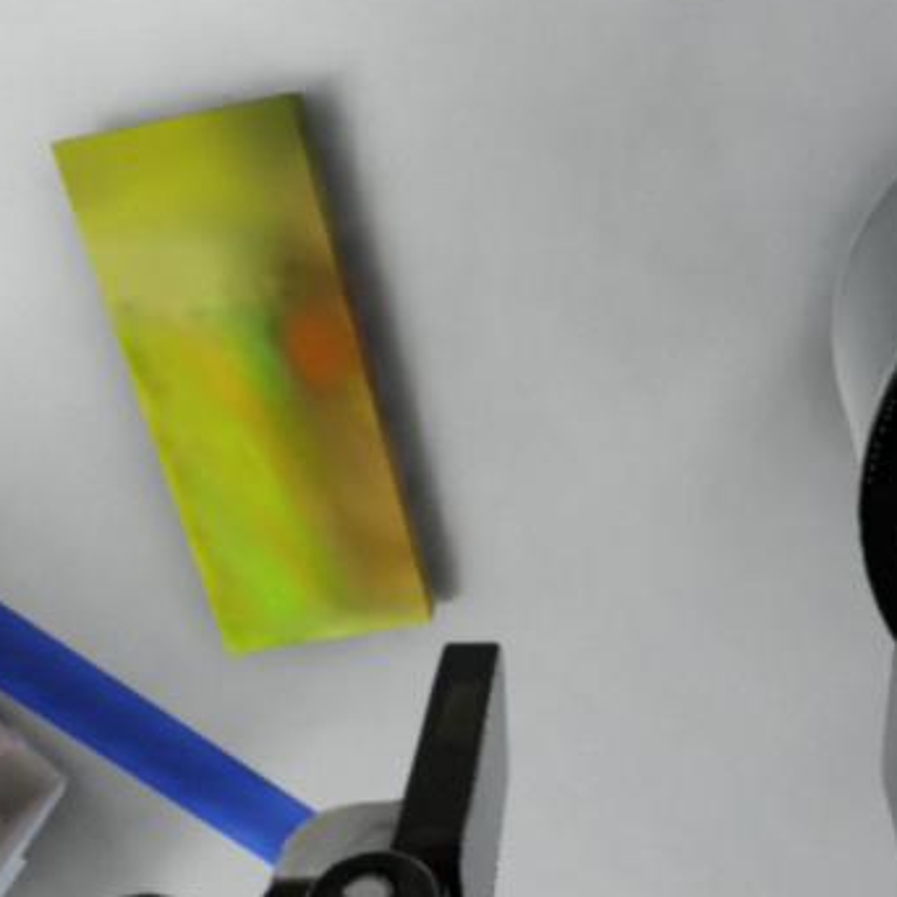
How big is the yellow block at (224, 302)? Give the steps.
True span ≈ 12.4 cm
Edge pixels: (175, 116), (313, 640)
Span in pixels = sqrt((313 - 175)^2 + (640 - 116)^2) = 542 px
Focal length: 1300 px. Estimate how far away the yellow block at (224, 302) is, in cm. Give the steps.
Distance = focal length * true span / span in pixels = 1300 * 12.4 / 542 = 29.7 cm
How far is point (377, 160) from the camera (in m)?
0.28
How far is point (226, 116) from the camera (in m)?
0.26
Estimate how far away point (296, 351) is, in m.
0.28
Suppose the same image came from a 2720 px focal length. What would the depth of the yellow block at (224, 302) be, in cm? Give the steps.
Distance = focal length * true span / span in pixels = 2720 * 12.4 / 542 = 62.2 cm
